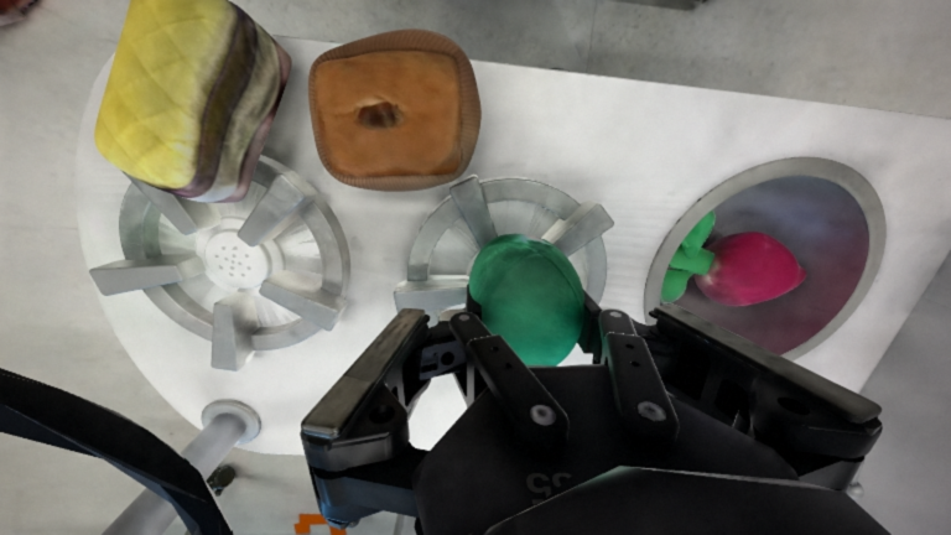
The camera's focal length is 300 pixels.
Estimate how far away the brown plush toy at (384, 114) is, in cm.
12.7
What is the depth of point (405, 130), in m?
0.123
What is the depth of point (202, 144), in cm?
12.8
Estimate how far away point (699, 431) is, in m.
0.073
